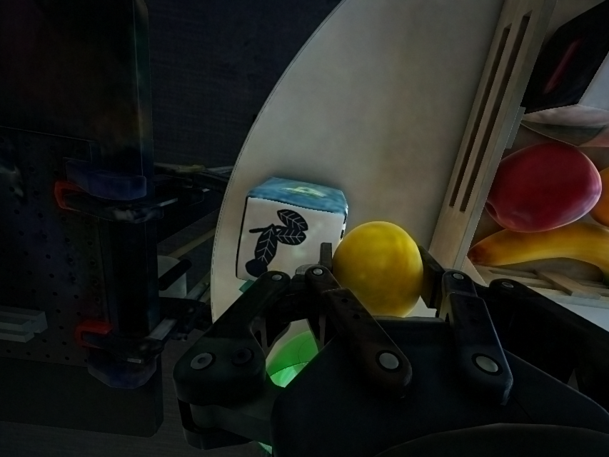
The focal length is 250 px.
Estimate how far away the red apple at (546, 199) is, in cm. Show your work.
Actual span: about 7.2 cm
Edge pixels: (521, 149), (560, 227)
Span in the image = sqrt((560 - 521)^2 + (227 - 149)^2) = 87 px
Distance from the camera = focal length * actual span / span in the image = 250 * 7.2 / 87 = 20.7 cm
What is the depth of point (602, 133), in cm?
19.0
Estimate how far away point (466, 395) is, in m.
0.064
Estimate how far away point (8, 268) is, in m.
0.304
